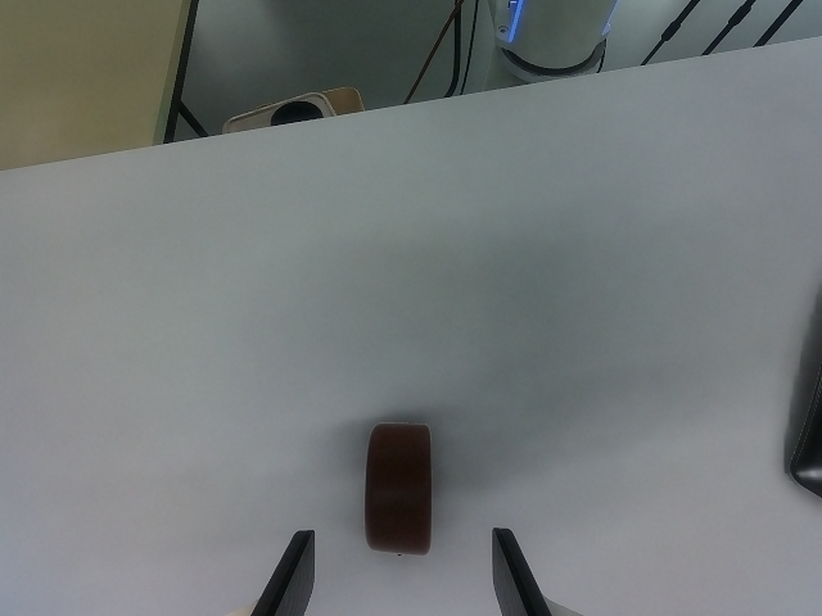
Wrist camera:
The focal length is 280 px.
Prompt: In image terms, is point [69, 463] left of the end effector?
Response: Yes.

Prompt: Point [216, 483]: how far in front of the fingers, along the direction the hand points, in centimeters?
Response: 6.3 cm.

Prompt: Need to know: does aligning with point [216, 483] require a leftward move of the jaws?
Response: Yes.

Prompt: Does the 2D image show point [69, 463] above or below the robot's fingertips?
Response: Above.

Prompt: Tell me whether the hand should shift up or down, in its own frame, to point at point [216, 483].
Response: Down.

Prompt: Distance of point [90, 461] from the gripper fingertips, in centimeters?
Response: 21.0 cm.

